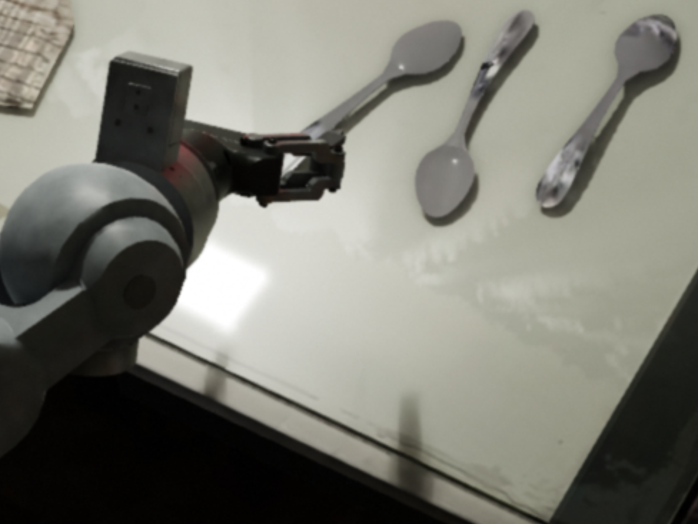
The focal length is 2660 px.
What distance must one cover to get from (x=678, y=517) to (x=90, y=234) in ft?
2.927

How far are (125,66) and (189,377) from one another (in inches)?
13.64

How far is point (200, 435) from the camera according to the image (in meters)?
2.581

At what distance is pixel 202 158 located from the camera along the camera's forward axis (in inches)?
57.88

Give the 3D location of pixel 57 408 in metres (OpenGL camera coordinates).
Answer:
(-0.285, -0.144, -2.608)

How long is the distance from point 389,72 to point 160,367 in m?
0.272

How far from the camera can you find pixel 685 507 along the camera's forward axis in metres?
2.123

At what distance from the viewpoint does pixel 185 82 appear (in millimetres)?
1418

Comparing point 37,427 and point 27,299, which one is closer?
point 27,299

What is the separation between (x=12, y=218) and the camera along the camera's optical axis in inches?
53.77

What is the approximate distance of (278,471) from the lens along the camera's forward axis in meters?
2.554

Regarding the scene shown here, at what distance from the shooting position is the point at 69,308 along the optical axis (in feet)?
4.370

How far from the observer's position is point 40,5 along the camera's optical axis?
1.878m

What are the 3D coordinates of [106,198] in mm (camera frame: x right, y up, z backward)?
(-123, 32, -1346)

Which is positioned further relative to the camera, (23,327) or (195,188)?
(195,188)

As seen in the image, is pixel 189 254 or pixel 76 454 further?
pixel 76 454

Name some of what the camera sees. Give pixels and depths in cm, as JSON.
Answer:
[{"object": "metal spoon", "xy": [439, 191], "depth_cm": 177.1}]

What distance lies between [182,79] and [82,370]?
16.5cm
